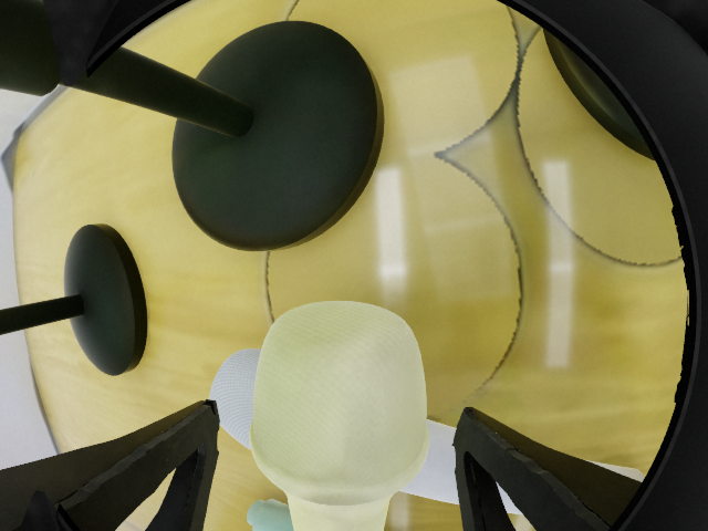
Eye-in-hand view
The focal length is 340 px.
Prompt: Which is the more distant of the black microphone stand at pixel (238,163) and the cream microphone at pixel (325,353)?
Response: black microphone stand

Prompt: Which is the more distant of the spot at pixel (386,347) and the spot at pixel (224,94)?
Response: spot at pixel (224,94)

Prompt: Which is the more distant of the spot at pixel (422,459) and the spot at pixel (355,125)?
Response: spot at pixel (355,125)

Prompt: Which is the more distant of the spot at pixel (379,364) and the spot at pixel (116,311)?
Response: spot at pixel (116,311)

Prompt: What is the distance between the spot at pixel (116,311) and the cream microphone at pixel (325,353), measured point to point? [m] No need to be exact.
Response: 0.19

Prompt: Range to the spot at pixel (178,436)? [m] No need to be exact.
Response: 0.07

